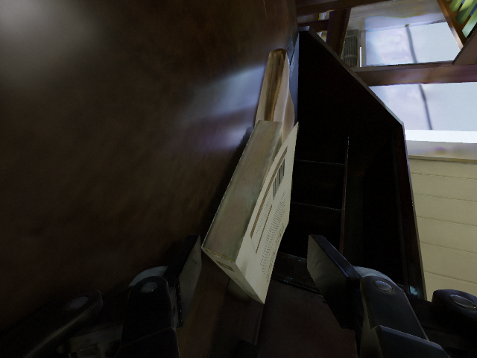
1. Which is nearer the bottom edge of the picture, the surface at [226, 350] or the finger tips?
the surface at [226, 350]
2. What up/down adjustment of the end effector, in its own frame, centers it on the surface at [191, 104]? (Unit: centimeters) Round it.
up 8 centimeters
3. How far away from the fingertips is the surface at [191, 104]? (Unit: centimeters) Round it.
~9 centimeters
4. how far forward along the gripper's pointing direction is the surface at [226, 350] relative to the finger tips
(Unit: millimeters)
~54 millimeters
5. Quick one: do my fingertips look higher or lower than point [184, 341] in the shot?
higher
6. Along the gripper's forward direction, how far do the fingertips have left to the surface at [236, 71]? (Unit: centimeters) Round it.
~6 centimeters
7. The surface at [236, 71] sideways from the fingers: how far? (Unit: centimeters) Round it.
left 1 centimeter
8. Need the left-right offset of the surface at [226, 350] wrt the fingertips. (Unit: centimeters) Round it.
left 2 centimeters
